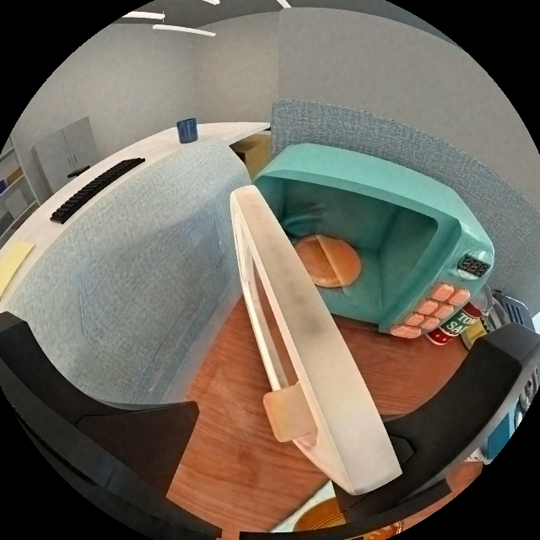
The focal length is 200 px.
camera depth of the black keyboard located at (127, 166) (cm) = 48.1
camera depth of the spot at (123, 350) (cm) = 17.4
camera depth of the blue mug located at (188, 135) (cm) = 61.4
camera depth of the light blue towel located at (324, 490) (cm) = 9.3
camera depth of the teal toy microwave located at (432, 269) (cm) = 12.0
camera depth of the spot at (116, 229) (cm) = 18.3
